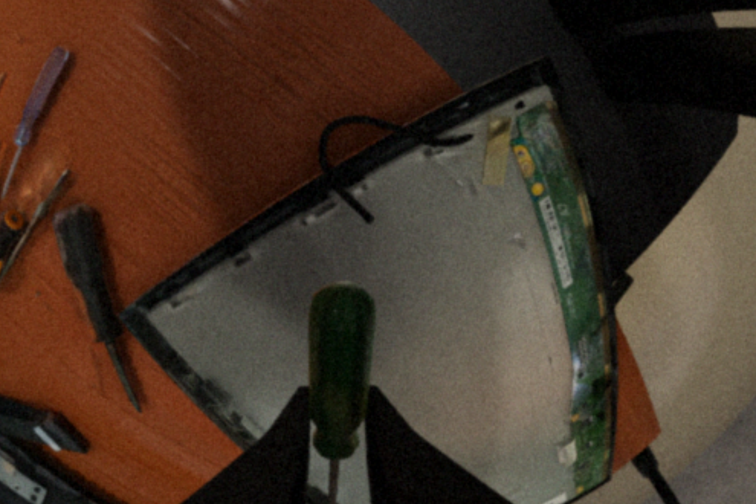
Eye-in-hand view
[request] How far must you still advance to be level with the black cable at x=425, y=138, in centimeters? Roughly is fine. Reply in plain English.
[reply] In the pointing direction, the distance still to close between the jaws and the black cable at x=425, y=138 is 5 cm.
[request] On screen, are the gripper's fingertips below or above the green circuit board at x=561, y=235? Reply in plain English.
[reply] In the picture, the gripper's fingertips are below the green circuit board at x=561, y=235.
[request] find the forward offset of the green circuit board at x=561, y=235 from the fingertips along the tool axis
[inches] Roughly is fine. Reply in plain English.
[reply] The approach depth from the fingertips to the green circuit board at x=561, y=235 is about 2 in.
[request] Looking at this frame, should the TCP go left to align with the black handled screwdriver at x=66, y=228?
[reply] yes
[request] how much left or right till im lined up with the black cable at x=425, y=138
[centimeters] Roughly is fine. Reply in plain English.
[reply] Relative to the jaws, the side-to-side position of the black cable at x=425, y=138 is 3 cm right.
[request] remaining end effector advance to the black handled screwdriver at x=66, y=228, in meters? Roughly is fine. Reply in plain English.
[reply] Ignoring sideways offset, the black handled screwdriver at x=66, y=228 is ahead of the fingertips along the tool axis by 0.05 m.
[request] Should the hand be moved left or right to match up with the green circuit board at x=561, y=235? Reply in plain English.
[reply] With respect to the fingers, the green circuit board at x=561, y=235 is located on the right.
